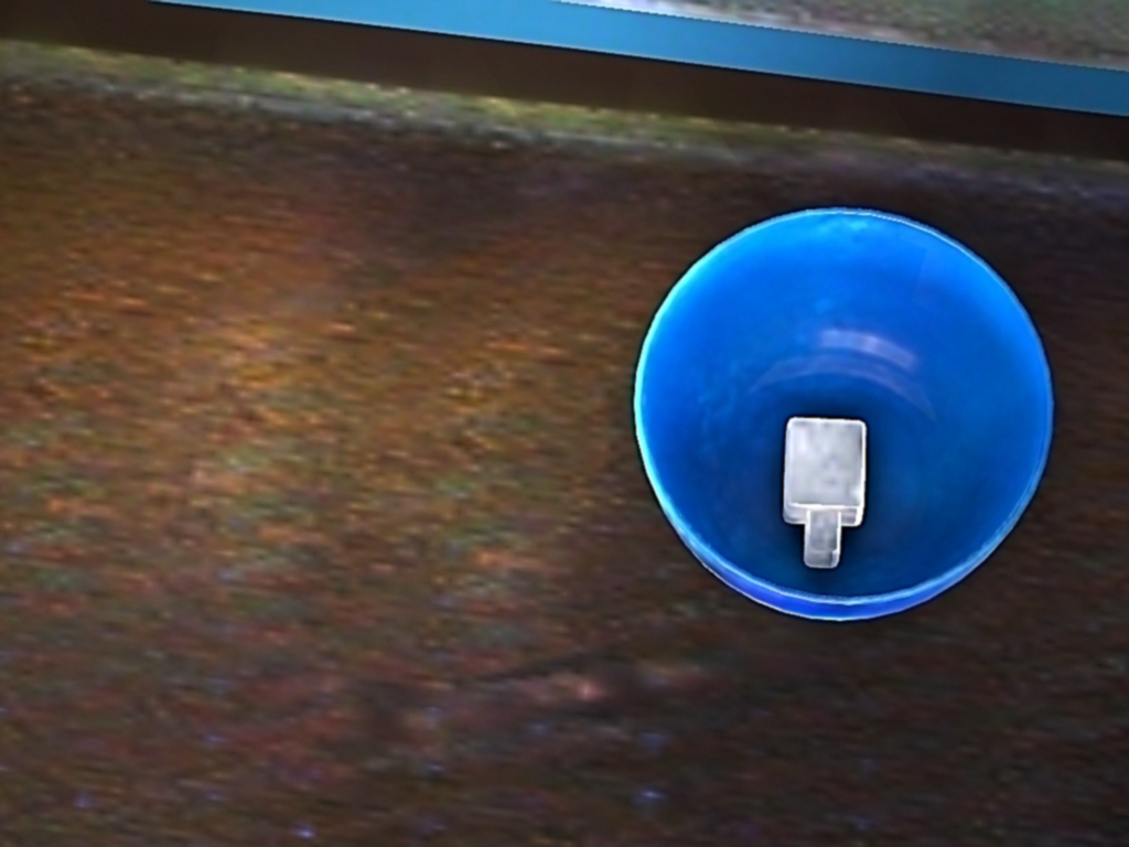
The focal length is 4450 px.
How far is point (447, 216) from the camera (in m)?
1.004
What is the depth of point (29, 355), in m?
0.993
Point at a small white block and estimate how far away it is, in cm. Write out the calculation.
Location: (819, 463)
Edges: (821, 567), (826, 419)
Apparent size = √((826 - 821)² + (567 - 419)²) = 148 px
True size ≈ 3.3 cm
Depth = focal length × true size / apparent size = 4450 × 3.3 / 148 = 99.2 cm
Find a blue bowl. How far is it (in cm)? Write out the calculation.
Location: (889, 324)
Edges: (695, 263), (987, 556)
Apparent size = √((987 - 695)² + (556 - 263)²) = 414 px
True size ≈ 8.8 cm
Depth = focal length × true size / apparent size = 4450 × 8.8 / 414 = 94.6 cm
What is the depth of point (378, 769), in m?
0.962
